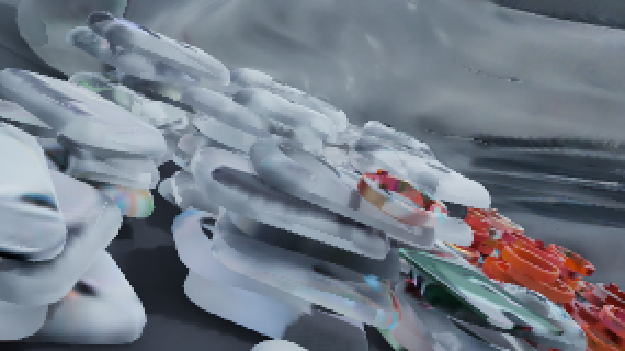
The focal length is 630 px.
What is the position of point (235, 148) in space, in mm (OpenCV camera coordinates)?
(-26, -9, 206)

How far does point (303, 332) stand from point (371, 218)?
34 mm

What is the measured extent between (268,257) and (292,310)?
0.062ft

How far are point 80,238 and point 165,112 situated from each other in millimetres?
123

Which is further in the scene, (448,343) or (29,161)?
(448,343)

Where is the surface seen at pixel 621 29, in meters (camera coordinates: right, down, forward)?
(0.176, -0.082, 0.378)

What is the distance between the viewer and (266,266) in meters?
0.15

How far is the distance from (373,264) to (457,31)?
282 mm

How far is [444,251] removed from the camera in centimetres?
24.3

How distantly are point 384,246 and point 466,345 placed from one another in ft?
0.11

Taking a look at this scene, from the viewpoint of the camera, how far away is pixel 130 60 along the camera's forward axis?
0.22m

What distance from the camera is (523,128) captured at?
39.3cm

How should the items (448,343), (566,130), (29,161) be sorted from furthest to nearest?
1. (566,130)
2. (448,343)
3. (29,161)

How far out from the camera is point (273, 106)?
199 mm

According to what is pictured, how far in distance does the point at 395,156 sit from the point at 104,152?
0.11 meters

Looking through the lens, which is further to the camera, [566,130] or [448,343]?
[566,130]

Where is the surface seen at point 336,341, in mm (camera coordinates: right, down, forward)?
(6, 43, 161)

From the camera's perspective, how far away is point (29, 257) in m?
0.10

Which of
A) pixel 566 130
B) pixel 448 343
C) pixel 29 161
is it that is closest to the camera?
pixel 29 161

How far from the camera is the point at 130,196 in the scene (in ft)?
0.56

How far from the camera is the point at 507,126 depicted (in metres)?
0.40

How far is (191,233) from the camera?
16.7 cm
